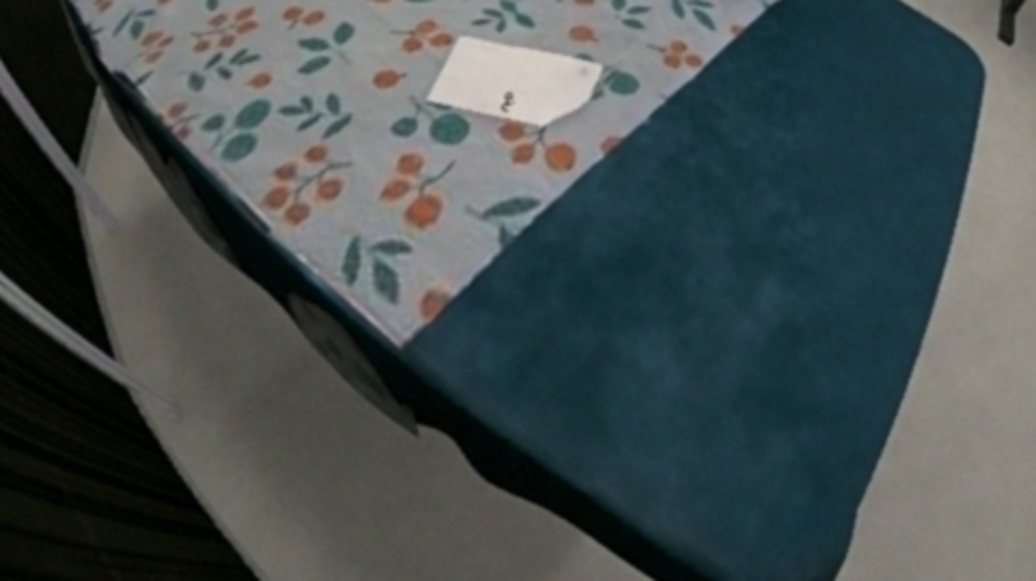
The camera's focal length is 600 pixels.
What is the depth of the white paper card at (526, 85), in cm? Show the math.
Real size ≈ 14.0 cm
Endpoints: (441, 69), (589, 98)
Size in the image = √((589 - 441)² + (98 - 69)²) = 151 px
Depth = focal length · real size / size in the image = 600 · 14.0 / 151 = 55.6 cm
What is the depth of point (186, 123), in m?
0.464
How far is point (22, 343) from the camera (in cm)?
50.3
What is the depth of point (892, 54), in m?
0.650
